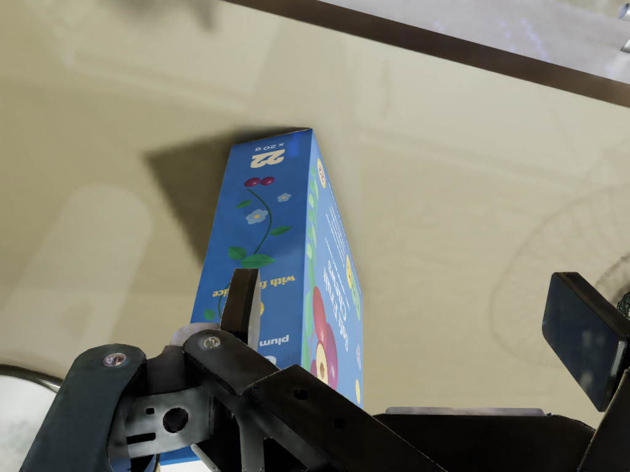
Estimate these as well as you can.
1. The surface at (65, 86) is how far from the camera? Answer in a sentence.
I'd say 34.2 cm.
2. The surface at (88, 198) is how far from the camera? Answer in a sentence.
I'd say 40.5 cm.
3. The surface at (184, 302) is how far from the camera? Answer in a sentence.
I'd say 48.2 cm.
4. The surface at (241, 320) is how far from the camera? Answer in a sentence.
I'd say 12.7 cm.
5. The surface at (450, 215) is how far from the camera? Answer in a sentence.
I'd say 39.6 cm.
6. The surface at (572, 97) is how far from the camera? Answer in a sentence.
I'd say 32.6 cm.
